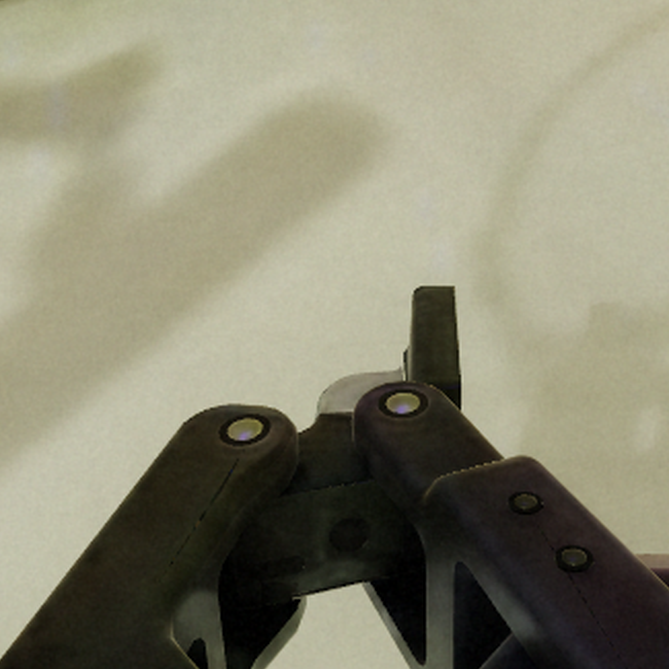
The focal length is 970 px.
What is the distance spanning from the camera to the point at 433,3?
435 millimetres

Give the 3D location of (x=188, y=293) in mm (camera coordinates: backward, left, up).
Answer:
(-343, 49, 15)

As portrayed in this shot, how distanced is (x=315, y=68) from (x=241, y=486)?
34.1 centimetres

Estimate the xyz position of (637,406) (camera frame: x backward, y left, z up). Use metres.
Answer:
(-0.260, -0.082, -0.020)

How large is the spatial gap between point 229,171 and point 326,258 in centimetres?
7.4

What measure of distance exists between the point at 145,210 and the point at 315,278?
0.089 meters

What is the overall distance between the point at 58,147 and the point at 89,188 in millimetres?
41

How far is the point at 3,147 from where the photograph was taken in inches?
17.47

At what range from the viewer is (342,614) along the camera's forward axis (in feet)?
0.807

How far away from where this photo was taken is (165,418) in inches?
12.05

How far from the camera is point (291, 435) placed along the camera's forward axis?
11.5cm

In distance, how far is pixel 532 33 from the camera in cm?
39.6

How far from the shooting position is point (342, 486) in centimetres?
11.6

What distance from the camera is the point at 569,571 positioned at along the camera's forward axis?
82mm

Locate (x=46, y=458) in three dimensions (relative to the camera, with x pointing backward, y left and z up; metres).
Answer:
(-0.309, 0.085, -0.036)

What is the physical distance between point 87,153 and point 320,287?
151mm

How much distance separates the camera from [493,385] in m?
0.279
